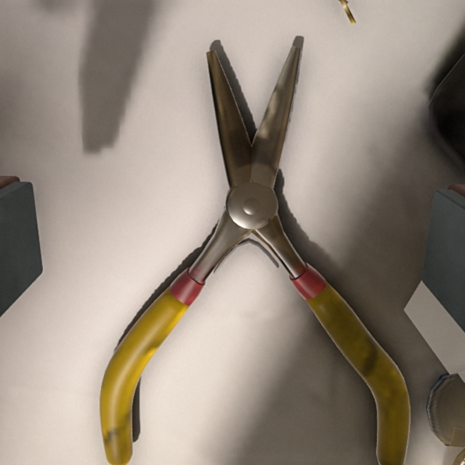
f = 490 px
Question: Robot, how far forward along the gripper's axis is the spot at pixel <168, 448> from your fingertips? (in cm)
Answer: 1.7cm

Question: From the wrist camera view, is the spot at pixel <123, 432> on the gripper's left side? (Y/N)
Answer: Y

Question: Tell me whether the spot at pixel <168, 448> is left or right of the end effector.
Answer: Left

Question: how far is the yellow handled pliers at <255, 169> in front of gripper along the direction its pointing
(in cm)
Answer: 1.3cm

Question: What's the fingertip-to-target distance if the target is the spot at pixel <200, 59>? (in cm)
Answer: 4.0cm

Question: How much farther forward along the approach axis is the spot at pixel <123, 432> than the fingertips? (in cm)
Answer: 0.9cm

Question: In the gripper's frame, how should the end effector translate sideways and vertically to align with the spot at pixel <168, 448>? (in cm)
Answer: 2.0cm left / 8.3cm down

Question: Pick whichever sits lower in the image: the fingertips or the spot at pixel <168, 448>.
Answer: The spot at pixel <168, 448>

